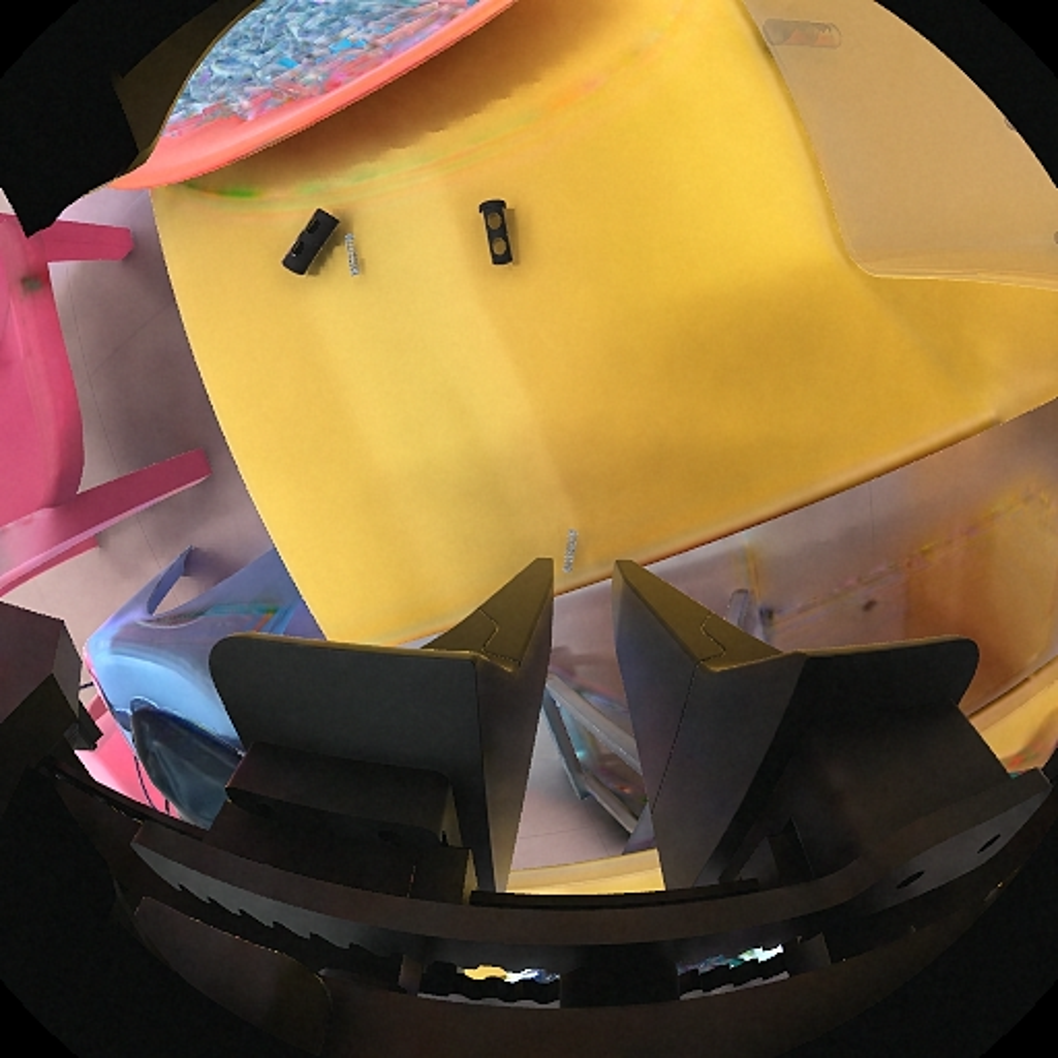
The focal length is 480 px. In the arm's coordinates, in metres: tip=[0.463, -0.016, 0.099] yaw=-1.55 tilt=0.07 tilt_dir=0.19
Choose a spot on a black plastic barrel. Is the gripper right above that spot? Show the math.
Black plastic barrel: pixel (304, 242)
Spot straight below the gripper: (578, 545)
Offset right in the image ~ -0.073 m
Offset up in the image ~ 0.087 m
Image right, in the arm's axes = (cos(yaw), sin(yaw)) = (cos(-1.55), sin(-1.55)) = (0.021, -1.000)
Image up, in the arm's axes = (-sin(yaw), cos(yaw)) = (1.000, 0.021)
Move = offset right * image right + offset up * image up = -0.073 * (0.021, -1.000) + 0.087 * (1.000, 0.021) = (0.085, 0.075) m
New position = tip + move = (0.463, -0.016) + (0.085, 0.075) = (0.548, 0.059) m
Distance to move = sqrt(0.085**2 + 0.075**2) = 0.113 m
Lined up (within 0.02 m)? 0.113 >= 0.02, so no
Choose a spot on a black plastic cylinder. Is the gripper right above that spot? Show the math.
Black plastic cylinder: pixel (488, 207)
Spot straight below the gripper: (578, 545)
Offset right in the image ~ -0.024 m
Offset up in the image ~ 0.091 m
Image right, in the arm's axes = (cos(yaw), sin(yaw)) = (cos(-1.55), sin(-1.55)) = (0.021, -1.000)
Image up, in the arm's axes = (-sin(yaw), cos(yaw)) = (1.000, 0.021)
Move = offset right * image right + offset up * image up = -0.024 * (0.021, -1.000) + 0.091 * (1.000, 0.021) = (0.090, 0.026) m
New position = tip + move = (0.463, -0.016) + (0.090, 0.026) = (0.553, 0.010) m
Distance to move = sqrt(0.090**2 + 0.026**2) = 0.094 m
Lined up (within 0.02 m)? 0.094 >= 0.02, so no
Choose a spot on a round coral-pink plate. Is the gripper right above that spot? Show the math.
Round coral-pink plate: pixel (203, 158)
Spot straight below the gripper: (578, 545)
Offset right in the image ~ -0.098 m
Offset up in the image ~ 0.113 m
Image right, in the arm's axes = (cos(yaw), sin(yaw)) = (cos(-1.55), sin(-1.55)) = (0.021, -1.000)
Image up, in the arm's axes = (-sin(yaw), cos(yaw)) = (1.000, 0.021)
Move = offset right * image right + offset up * image up = -0.098 * (0.021, -1.000) + 0.113 * (1.000, 0.021) = (0.111, 0.100) m
New position = tip + move = (0.463, -0.016) + (0.111, 0.100) = (0.574, 0.084) m
Distance to move = sqrt(0.111**2 + 0.100**2) = 0.149 m
Lined up (within 0.02 m)? 0.149 >= 0.02, so no
